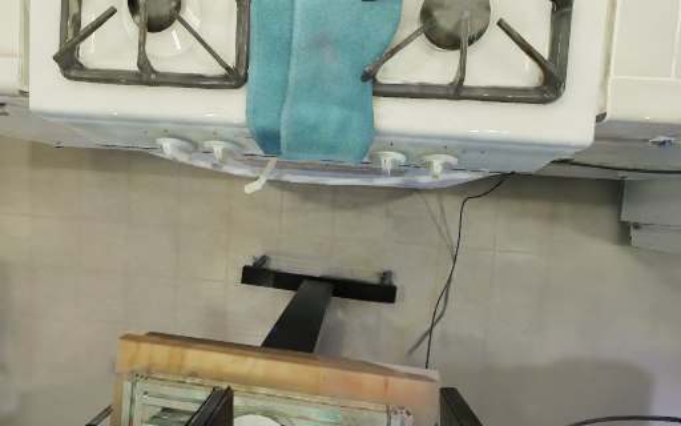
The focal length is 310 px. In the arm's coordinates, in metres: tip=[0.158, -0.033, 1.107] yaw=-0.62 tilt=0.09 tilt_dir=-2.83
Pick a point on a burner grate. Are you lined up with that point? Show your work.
Burner grate: at (551, 69)
Spot straight below the gripper: (355, 216)
Gap right in the picture ≈ 0.233 m
Gap up in the picture ≈ 0.229 m
Picture right, in the arm's axes = (cos(yaw), sin(yaw)) = (cos(-0.62), sin(-0.62)) = (0.814, -0.581)
Picture up, in the arm's axes = (-sin(yaw), cos(yaw)) = (0.581, 0.814)
Move = gap right × picture right + gap up × picture up = 0.233 × (0.814, -0.581) + 0.229 × (0.581, 0.814) = (0.323, 0.051) m
Goal = tip + move = (0.158, -0.033) + (0.323, 0.051) = (0.481, 0.018) m
Length of the move = √(0.323² + 0.051²) = 0.327 m
Lined up (within 0.02 m)? 0.327 ≥ 0.02, so no
